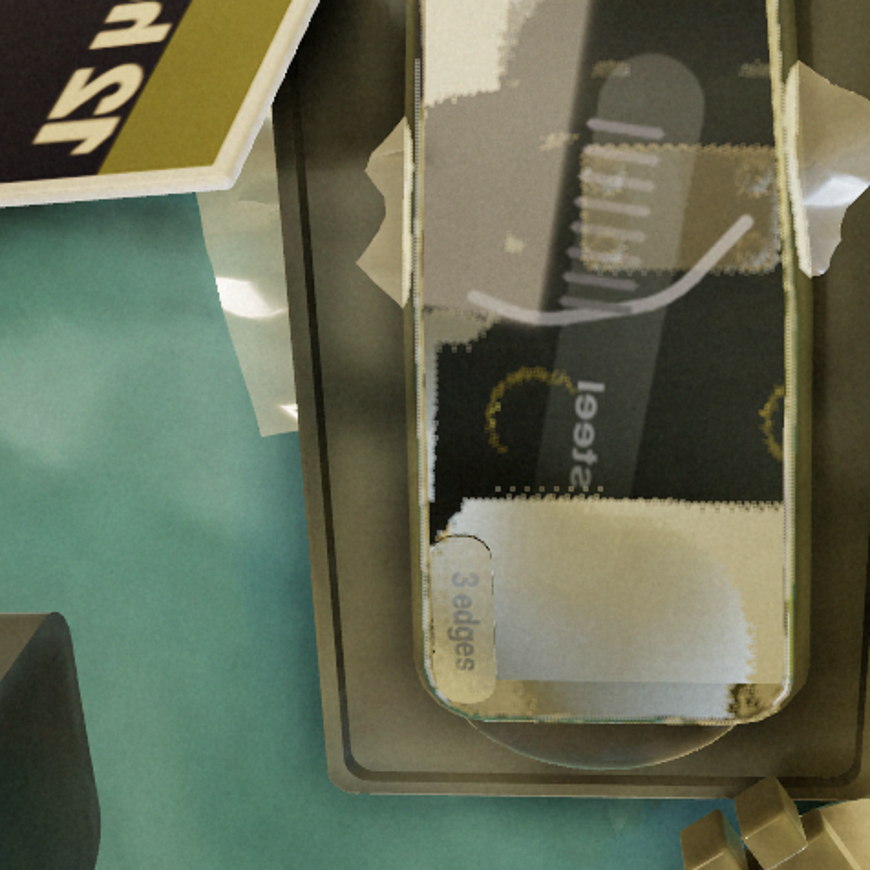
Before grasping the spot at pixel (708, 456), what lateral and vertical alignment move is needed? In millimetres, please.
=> right 4 millimetres; up 4 millimetres
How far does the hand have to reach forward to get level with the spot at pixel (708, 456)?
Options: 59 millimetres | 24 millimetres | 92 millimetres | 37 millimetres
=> 24 millimetres
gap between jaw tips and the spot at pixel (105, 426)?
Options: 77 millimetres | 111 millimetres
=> 77 millimetres
